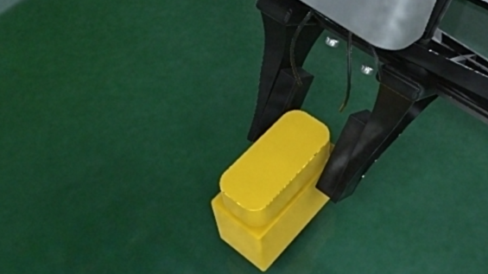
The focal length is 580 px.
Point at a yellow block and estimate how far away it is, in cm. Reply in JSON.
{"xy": [284, 157], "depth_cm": 27.1}
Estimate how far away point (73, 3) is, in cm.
44.1
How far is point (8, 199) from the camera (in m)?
0.344
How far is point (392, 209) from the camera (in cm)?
32.9
